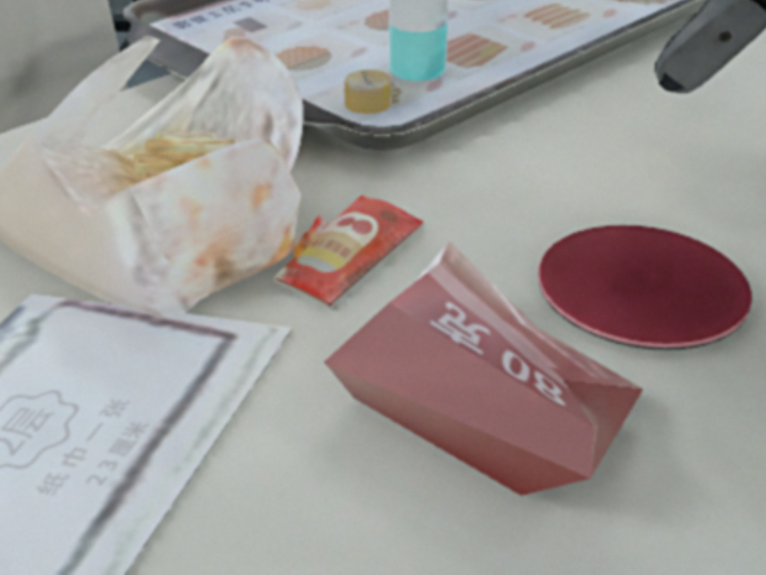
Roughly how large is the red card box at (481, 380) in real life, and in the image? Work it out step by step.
Actual span: about 9.3 cm
Edge pixels: (384, 306), (595, 467)
Apparent span = sqrt((595 - 384)^2 + (467 - 306)^2) = 265 px
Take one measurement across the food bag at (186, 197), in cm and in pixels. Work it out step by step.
Actual span: about 12.9 cm
Edge pixels: (76, 87), (259, 270)
Apparent span = sqrt((259 - 76)^2 + (270 - 87)^2) = 259 px
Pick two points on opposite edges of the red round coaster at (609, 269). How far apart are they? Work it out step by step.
Actual span: about 9.1 cm
Edge pixels: (540, 287), (749, 287)
Apparent span = 749 - 540 = 209 px
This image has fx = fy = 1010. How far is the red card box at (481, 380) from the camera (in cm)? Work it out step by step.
Distance = focal length * actual span / apparent span = 1010 * 9.3 / 265 = 35.4 cm
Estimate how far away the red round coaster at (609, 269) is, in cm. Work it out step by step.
Distance = focal length * actual span / apparent span = 1010 * 9.1 / 209 = 44.0 cm
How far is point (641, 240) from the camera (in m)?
0.481
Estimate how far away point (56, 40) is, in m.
0.901
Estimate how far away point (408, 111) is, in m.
0.609
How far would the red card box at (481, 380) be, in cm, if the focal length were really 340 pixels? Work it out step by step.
Distance = focal length * actual span / apparent span = 340 * 9.3 / 265 = 11.9 cm
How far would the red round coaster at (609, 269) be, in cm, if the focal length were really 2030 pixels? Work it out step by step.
Distance = focal length * actual span / apparent span = 2030 * 9.1 / 209 = 88.4 cm
